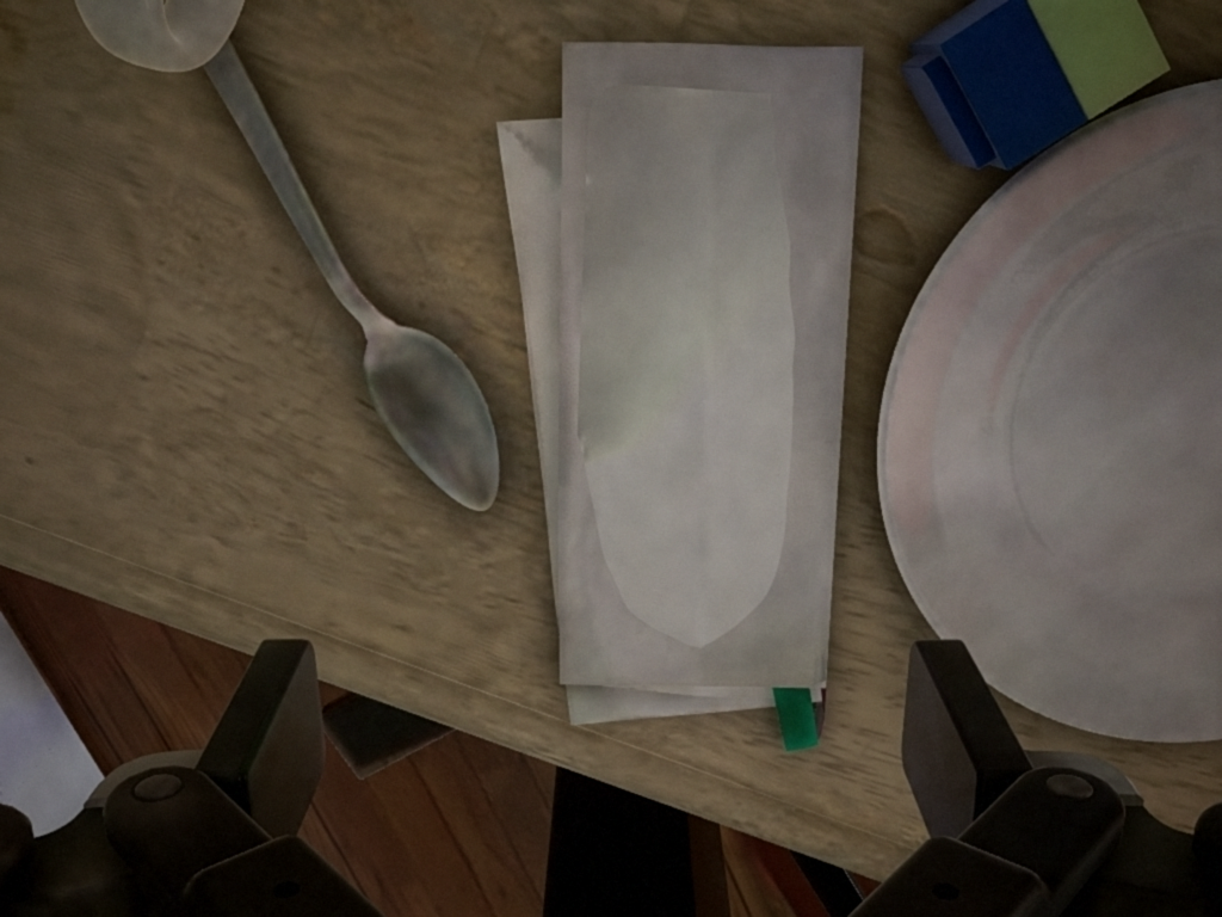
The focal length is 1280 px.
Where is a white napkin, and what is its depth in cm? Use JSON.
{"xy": [624, 219], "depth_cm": 31.3}
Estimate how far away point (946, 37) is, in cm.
27.8
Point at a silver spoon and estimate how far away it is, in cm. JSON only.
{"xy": [451, 410], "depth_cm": 33.0}
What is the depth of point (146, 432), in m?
0.33
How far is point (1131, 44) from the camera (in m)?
0.28
